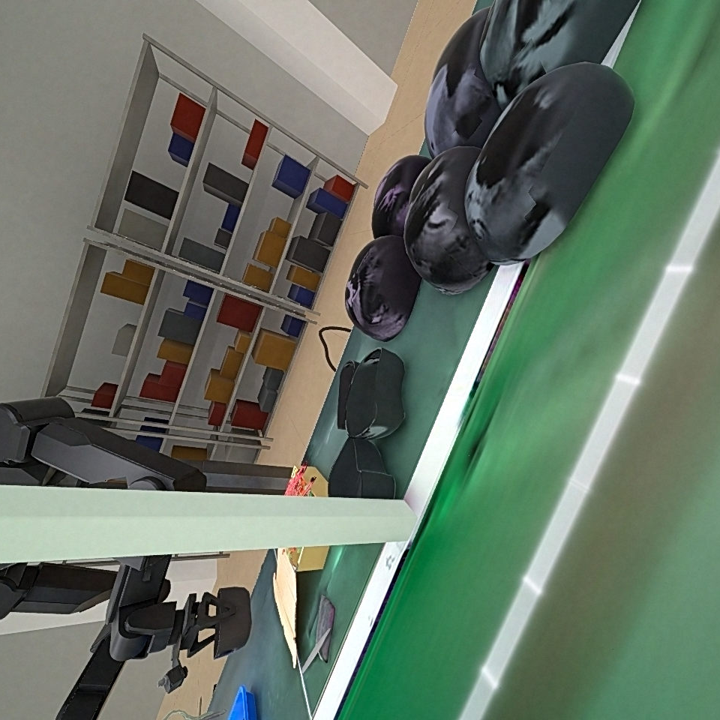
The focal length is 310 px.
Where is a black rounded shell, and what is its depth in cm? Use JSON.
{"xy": [549, 175], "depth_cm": 34.0}
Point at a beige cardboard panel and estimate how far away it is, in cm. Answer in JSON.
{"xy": [283, 591], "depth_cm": 66.3}
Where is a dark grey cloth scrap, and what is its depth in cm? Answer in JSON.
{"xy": [324, 612], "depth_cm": 54.6}
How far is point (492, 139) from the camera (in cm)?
39.0
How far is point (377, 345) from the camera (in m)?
0.66
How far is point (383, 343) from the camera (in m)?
0.65
